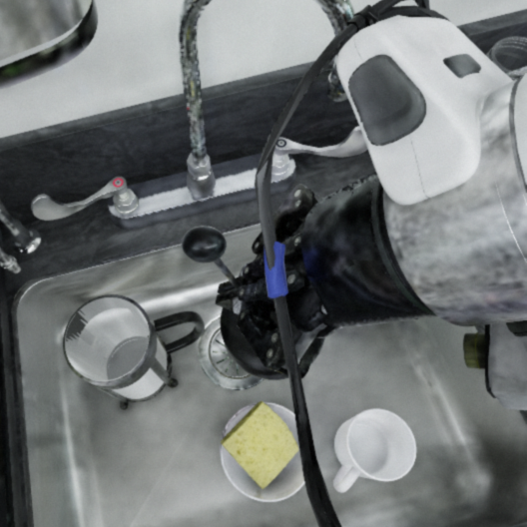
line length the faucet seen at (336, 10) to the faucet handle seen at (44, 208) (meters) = 0.335
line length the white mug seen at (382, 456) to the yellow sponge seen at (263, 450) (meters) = 0.166
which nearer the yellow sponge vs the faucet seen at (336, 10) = faucet
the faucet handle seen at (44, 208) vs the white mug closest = faucet handle
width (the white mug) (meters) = 0.103
